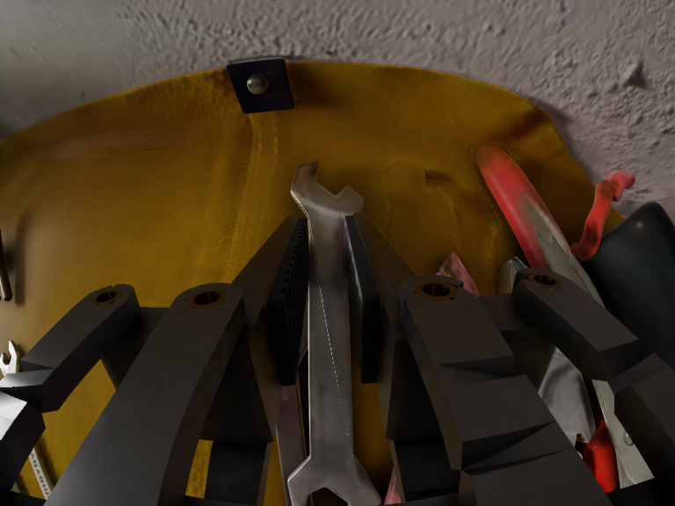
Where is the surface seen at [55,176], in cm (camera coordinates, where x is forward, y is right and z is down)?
(14.6, -19.4, -5.3)

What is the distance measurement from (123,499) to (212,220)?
130 millimetres

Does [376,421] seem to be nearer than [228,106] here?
Yes

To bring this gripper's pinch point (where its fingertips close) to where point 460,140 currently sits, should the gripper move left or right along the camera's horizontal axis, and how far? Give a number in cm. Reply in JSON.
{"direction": "right", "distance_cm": 6.3}

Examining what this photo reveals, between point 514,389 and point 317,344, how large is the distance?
0.274 ft

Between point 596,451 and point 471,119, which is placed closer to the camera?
point 596,451

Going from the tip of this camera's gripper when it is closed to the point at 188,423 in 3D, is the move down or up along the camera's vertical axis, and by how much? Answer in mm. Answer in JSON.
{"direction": "down", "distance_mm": 18}

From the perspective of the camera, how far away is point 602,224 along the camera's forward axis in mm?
91

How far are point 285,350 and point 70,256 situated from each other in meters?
0.150

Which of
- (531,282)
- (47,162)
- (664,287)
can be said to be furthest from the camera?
(47,162)

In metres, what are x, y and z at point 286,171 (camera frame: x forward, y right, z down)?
(0.141, -0.024, -0.038)

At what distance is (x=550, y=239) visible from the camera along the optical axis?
0.353ft

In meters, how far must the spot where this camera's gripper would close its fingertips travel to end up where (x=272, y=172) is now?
0.053

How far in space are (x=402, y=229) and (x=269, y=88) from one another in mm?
81

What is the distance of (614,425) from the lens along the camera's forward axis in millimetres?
67

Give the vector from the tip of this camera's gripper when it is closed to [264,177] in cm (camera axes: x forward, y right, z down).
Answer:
(2.8, -3.0, -3.3)

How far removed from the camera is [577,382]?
3.43 inches

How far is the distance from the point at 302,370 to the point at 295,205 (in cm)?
7.0

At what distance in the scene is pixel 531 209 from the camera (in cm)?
11.4

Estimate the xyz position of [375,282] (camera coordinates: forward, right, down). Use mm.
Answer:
(58, 7, 6)

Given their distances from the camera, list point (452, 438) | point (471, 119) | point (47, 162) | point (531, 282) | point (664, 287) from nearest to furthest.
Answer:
point (452, 438) < point (531, 282) < point (664, 287) < point (471, 119) < point (47, 162)

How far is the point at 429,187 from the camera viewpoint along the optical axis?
0.138 m

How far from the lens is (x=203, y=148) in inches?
5.71

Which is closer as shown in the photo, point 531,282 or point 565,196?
point 531,282

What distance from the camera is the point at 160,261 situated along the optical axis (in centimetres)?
12.3

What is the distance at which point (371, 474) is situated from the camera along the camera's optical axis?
0.091m

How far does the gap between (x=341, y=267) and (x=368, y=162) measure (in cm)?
5.7
